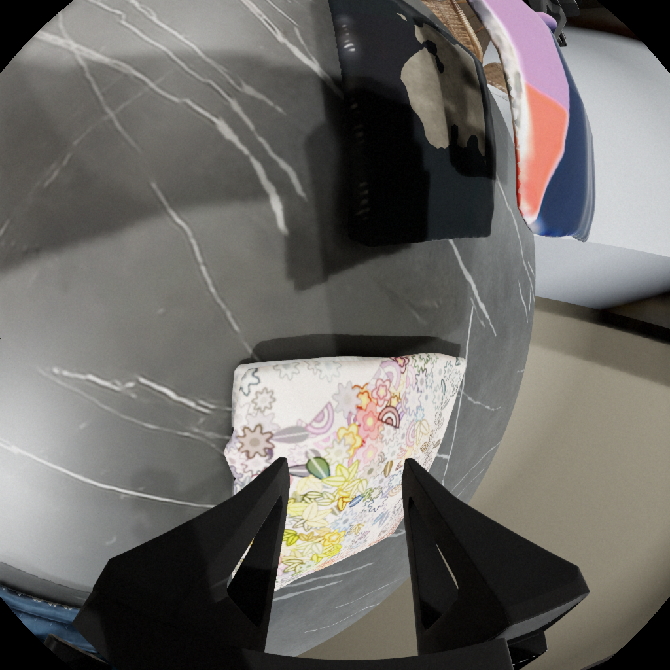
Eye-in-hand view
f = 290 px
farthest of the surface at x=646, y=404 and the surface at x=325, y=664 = surface at x=646, y=404
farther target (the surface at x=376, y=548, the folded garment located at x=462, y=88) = surface at x=376, y=548
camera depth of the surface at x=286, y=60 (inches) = 6
